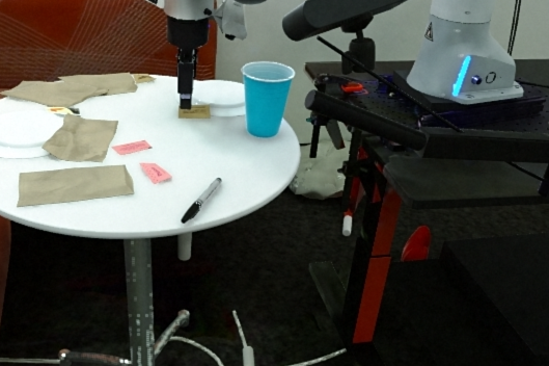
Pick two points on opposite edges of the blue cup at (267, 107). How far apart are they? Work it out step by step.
True span ≈ 14.0 cm
Endpoints: (267, 61), (267, 136)
Apparent span = 136 - 61 = 75 px
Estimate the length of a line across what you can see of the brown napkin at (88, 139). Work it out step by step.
True span ≈ 9.6 cm
Endpoints: (53, 134), (109, 143)
Apparent span = √((109 - 53)² + (143 - 134)²) = 57 px
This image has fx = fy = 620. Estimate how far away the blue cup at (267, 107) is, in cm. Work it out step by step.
Depth = focal length × true span / apparent span = 620 × 14.0 / 75 = 115.7 cm
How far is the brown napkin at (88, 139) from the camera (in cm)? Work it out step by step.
Depth = focal length × true span / apparent span = 620 × 9.6 / 57 = 104.4 cm
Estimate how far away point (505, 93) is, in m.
1.189
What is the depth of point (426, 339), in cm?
154.6
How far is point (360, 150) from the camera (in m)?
2.181
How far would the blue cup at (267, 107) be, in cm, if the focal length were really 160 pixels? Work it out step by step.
Depth = focal length × true span / apparent span = 160 × 14.0 / 75 = 29.9 cm
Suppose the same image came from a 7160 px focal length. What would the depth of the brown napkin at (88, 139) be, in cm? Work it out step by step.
Depth = focal length × true span / apparent span = 7160 × 9.6 / 57 = 1205.9 cm
